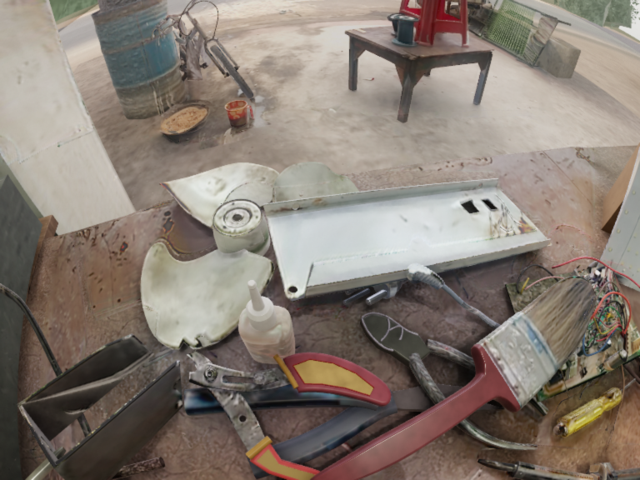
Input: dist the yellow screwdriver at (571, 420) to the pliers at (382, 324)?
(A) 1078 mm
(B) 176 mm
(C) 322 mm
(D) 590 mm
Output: B
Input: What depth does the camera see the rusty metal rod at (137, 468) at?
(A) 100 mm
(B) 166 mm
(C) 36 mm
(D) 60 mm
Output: B
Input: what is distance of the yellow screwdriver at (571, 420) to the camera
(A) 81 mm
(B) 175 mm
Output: B
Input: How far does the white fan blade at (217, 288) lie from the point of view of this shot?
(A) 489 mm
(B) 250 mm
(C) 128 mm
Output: B
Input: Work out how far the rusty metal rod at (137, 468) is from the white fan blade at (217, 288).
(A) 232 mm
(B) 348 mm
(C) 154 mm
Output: C
